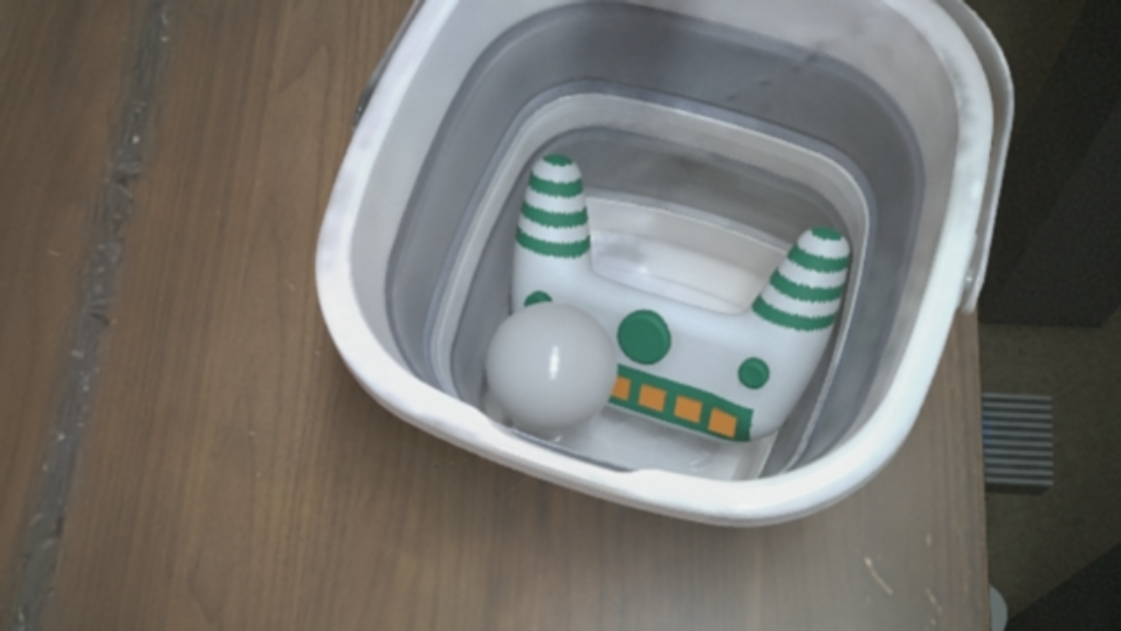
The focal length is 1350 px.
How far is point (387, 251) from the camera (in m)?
0.548
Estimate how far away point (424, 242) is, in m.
0.577
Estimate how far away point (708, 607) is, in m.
0.650
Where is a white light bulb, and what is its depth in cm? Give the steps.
Location: (557, 386)
Endpoints: (515, 312), (588, 422)
Size in the image = √((588 − 515)² + (422 − 312)²) = 132 px
Actual size ≈ 5.9 cm
Distance from the camera = focal length × actual size ÷ size in the image = 1350 × 5.9 ÷ 132 = 60.3 cm
